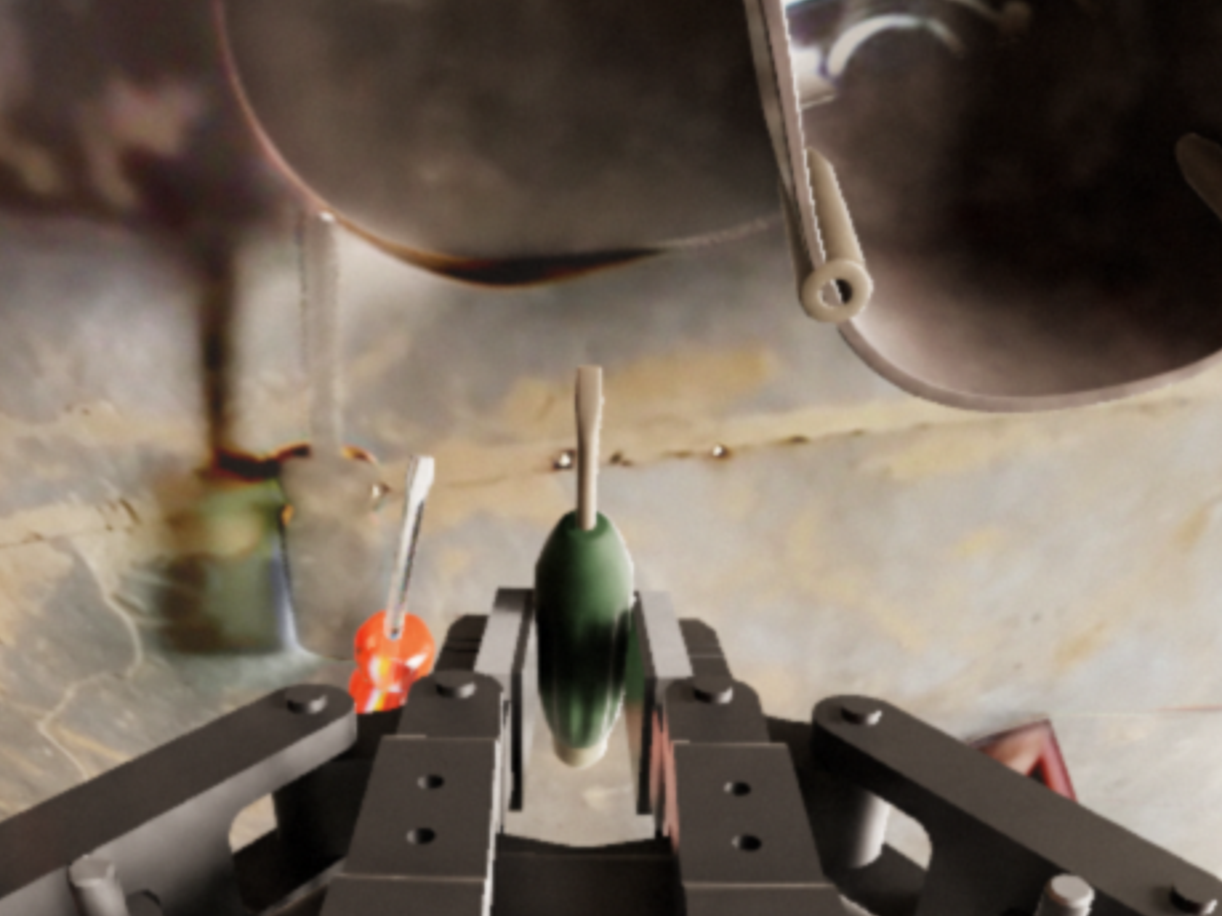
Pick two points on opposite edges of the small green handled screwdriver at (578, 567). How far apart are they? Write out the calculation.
Physical size ≈ 1.5 cm
Opposite edges: (535, 567), (632, 567)
Apparent size = 632 - 535 = 97 px
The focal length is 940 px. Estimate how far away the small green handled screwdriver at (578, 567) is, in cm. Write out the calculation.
Distance from the camera = focal length × physical size / apparent size = 940 × 1.5 / 97 = 14.5 cm
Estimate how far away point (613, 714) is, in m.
0.170
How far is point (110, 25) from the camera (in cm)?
18.0
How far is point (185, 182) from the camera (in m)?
0.210
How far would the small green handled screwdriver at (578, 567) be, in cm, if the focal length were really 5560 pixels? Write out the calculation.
Distance from the camera = focal length × physical size / apparent size = 5560 × 1.5 / 97 = 86.0 cm
